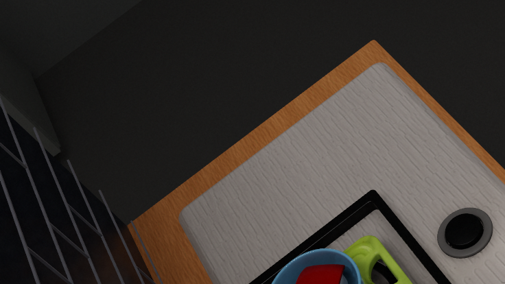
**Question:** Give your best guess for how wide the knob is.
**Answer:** roughly 44 mm

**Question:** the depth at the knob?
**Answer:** Approximately 773 mm.

